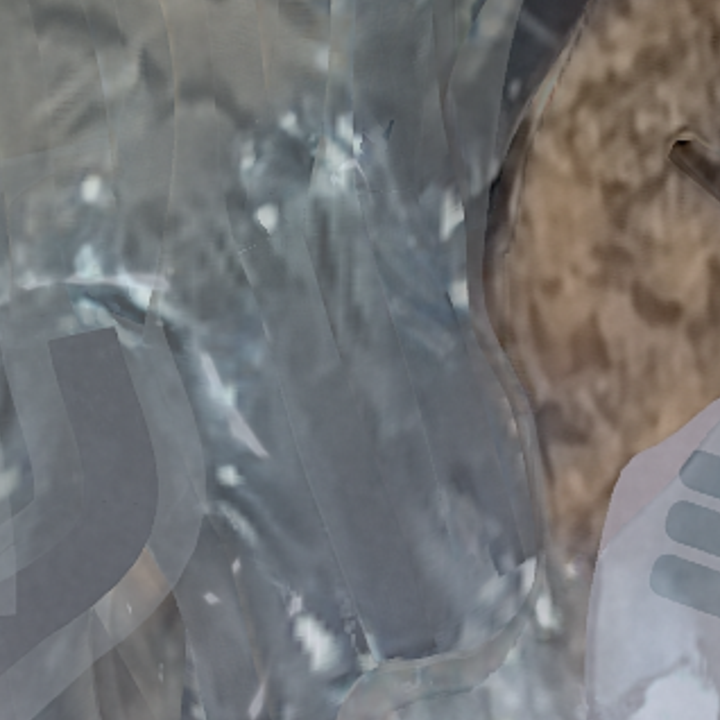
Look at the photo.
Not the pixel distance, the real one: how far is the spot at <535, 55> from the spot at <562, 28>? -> 2.6 centimetres
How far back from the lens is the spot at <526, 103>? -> 57.5 centimetres
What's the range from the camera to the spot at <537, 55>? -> 59.4 centimetres
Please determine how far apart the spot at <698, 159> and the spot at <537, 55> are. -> 9.0 centimetres
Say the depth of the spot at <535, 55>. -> 59.4 centimetres
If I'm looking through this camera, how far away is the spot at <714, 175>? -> 57.2 centimetres
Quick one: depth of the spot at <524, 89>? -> 57.9 centimetres
